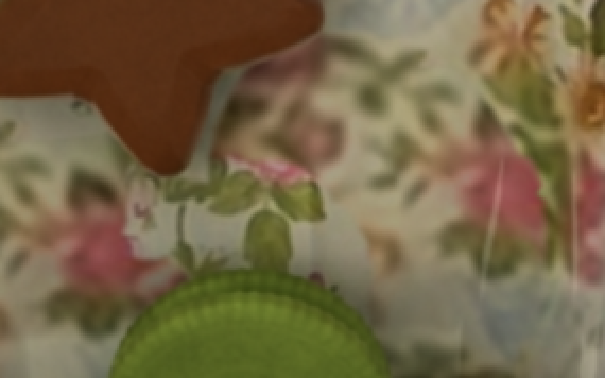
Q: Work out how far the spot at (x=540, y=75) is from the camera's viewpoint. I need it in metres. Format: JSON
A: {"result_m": 0.17}
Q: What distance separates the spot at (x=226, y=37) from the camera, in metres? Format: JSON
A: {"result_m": 0.16}
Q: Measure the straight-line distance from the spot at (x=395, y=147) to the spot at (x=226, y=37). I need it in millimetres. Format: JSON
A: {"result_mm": 33}
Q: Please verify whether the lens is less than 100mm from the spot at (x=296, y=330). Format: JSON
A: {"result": false}
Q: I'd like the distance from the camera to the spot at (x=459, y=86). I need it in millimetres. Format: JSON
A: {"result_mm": 176}
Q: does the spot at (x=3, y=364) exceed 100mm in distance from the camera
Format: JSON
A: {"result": true}
